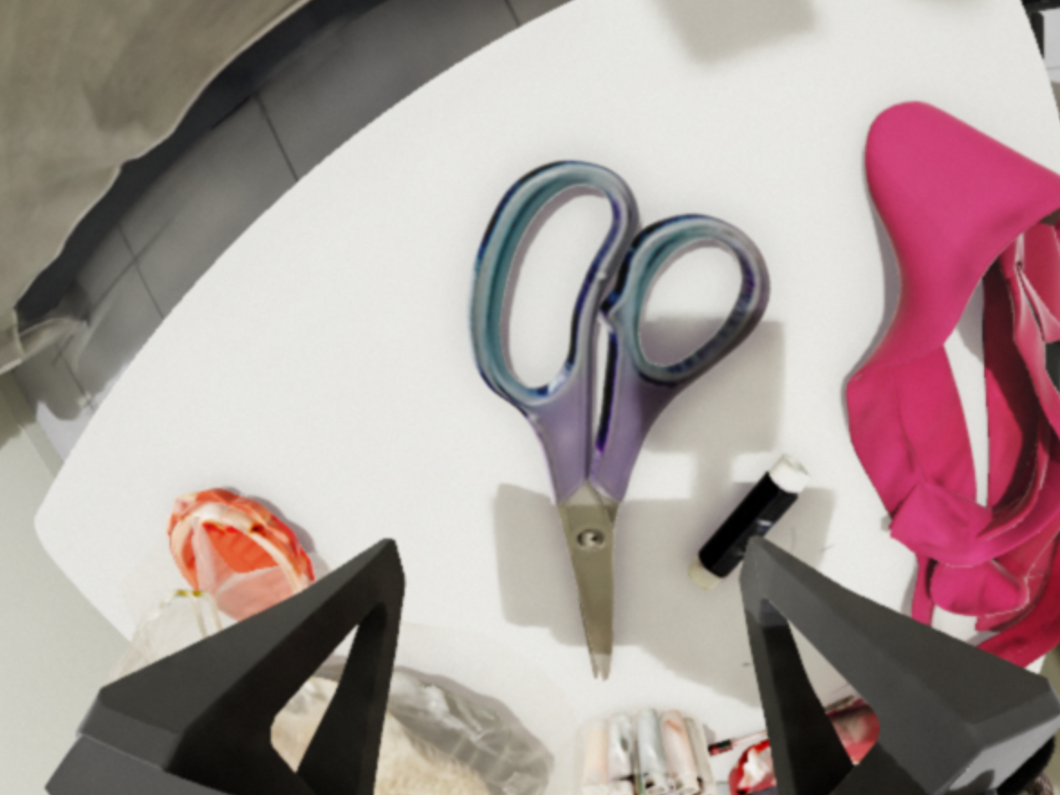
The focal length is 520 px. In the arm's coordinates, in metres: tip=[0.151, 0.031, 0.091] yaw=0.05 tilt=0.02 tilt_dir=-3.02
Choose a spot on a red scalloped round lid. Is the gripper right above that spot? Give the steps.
Red scalloped round lid: pixel (269, 546)
Where the gripper would land: (574, 440)
Error right in the image ≈ -0.125 m
Error up in the image ≈ -0.048 m
Image right, in the arm's axes = (cos(yaw), sin(yaw)) = (cos(0.05), sin(0.05)) = (0.999, 0.050)
Image up, in the arm's axes = (-sin(yaw), cos(yaw)) = (-0.050, 0.999)
Move = error right * image right + error up * image up = -0.125 * (0.999, 0.050) + (-0.048) * (-0.050, 0.999) = (-0.122, -0.054) m
New position = tip + move = (0.151, 0.031) + (-0.122, -0.054) = (0.029, -0.023) m
Distance to move = sqrt((-0.122)^2 + (-0.054)^2) = 0.133 m
Lined up (within 0.02 m)? 0.133 >= 0.02, so no
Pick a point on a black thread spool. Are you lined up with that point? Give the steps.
Black thread spool: pixel (748, 521)
Where the gripper would land: (574, 440)
Error right in the image ≈ 0.063 m
Error up in the image ≈ -0.033 m
Image right, in the arm's axes = (cos(yaw), sin(yaw)) = (cos(0.05), sin(0.05)) = (0.999, 0.050)
Image up, in the arm's axes = (-sin(yaw), cos(yaw)) = (-0.050, 0.999)
Move = error right * image right + error up * image up = 0.063 * (0.999, 0.050) + (-0.033) * (-0.050, 0.999) = (0.065, -0.030) m
New position = tip + move = (0.151, 0.031) + (0.065, -0.030) = (0.216, 0.001) m
Distance to move = sqrt(0.065^2 + (-0.030)^2) = 0.072 m
Lined up (within 0.02 m)? 0.072 >= 0.02, so no
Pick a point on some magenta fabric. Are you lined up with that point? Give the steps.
Magenta fabric: pixel (970, 203)
Where the gripper would land: (574, 440)
Error right in the image ≈ 0.113 m
Error up in the image ≈ 0.086 m
Image right, in the arm's axes = (cos(yaw), sin(yaw)) = (cos(0.05), sin(0.05)) = (0.999, 0.050)
Image up, in the arm's axes = (-sin(yaw), cos(yaw)) = (-0.050, 0.999)
Move = error right * image right + error up * image up = 0.113 * (0.999, 0.050) + 0.086 * (-0.050, 0.999) = (0.109, 0.092) m
New position = tip + move = (0.151, 0.031) + (0.109, 0.092) = (0.260, 0.123) m
Distance to move = sqrt(0.109^2 + 0.092^2) = 0.143 m
Lined up (within 0.02 m)? 0.143 >= 0.02, so no
